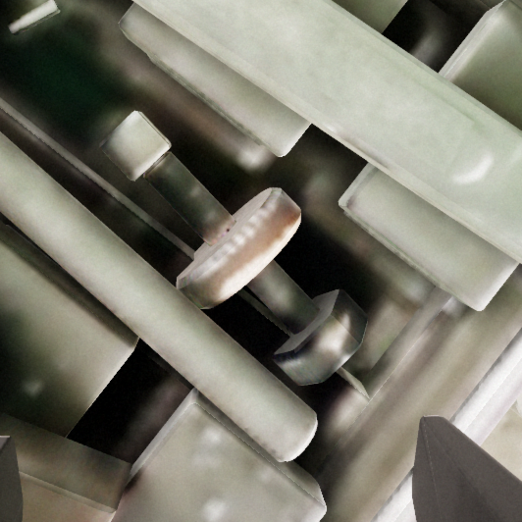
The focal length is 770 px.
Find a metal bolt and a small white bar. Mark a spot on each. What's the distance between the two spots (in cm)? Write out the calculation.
Metal bolt: at (310, 323), depth ≈ 17.4 cm
Small white bar: at (15, 28), depth ≈ 19.2 cm
Offset in the image plane ≈ 10.0 cm
Depth offset = 19.2 - 17.4 = 1.8 cm
Total distance = sqrt(offset in the image plane^2 + depth offset^2) = sqrt(10.0^2 + 1.8^2) = 10.2 cm
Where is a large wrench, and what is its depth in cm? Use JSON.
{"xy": [261, 17], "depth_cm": 15.2}
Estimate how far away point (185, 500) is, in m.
0.160
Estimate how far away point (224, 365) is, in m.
0.161
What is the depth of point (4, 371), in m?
0.162
